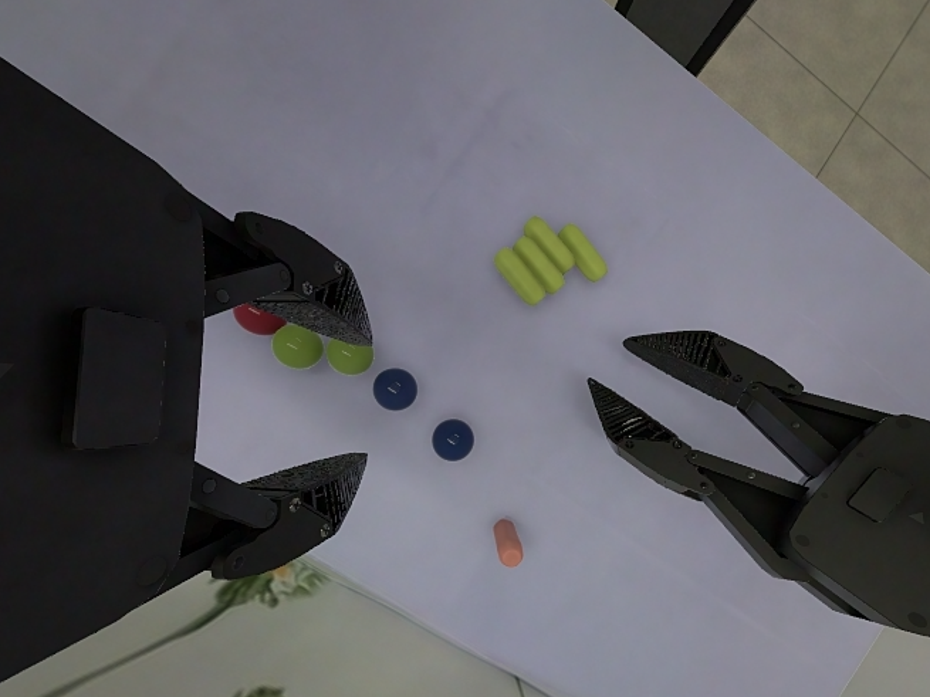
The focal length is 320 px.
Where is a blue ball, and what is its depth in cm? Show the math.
Location: (389, 382)
Endpoints: (372, 389), (417, 389)
Size in pixels = 417 − 372 = 45 px
Actual size ≈ 3.3 cm
Depth = focal length × actual size ÷ size in pixels = 320 × 3.3 ÷ 45 = 23.5 cm
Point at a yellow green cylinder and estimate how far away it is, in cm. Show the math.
Location: (509, 264)
Endpoints: (498, 251), (539, 300)
Size in pixels = √((539 − 498)² + (300 − 251)²) = 64 px
Actual size ≈ 5.2 cm
Depth = focal length × actual size ÷ size in pixels = 320 × 5.2 ÷ 64 = 26.0 cm
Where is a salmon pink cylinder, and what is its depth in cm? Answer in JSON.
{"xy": [501, 533], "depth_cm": 25.6}
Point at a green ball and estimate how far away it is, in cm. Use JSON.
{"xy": [300, 344], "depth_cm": 23.3}
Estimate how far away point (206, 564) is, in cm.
8.6
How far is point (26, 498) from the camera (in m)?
0.043
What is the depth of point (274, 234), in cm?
10.1
